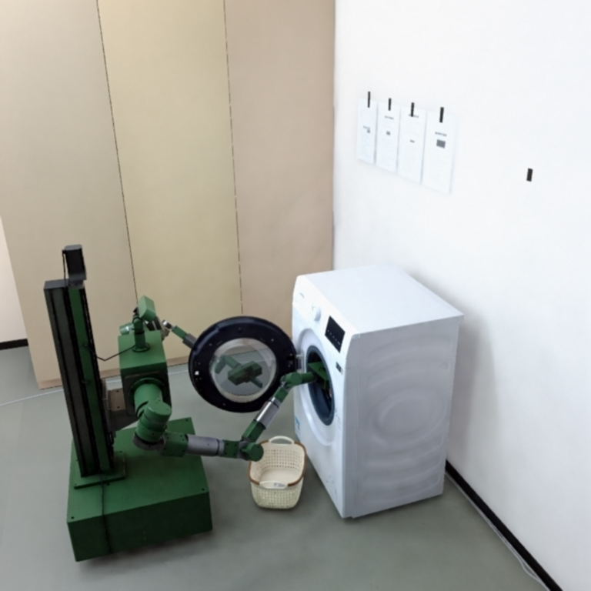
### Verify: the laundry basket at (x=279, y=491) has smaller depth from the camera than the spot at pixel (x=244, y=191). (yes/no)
Yes.

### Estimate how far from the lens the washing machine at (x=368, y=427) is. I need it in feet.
7.3 feet.

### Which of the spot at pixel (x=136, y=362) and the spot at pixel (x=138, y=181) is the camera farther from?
The spot at pixel (x=138, y=181).

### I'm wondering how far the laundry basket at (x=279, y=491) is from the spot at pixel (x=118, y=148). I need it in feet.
6.1 feet.

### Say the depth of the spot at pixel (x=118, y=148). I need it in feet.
9.9 feet.

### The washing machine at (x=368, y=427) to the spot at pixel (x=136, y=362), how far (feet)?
2.9 feet.

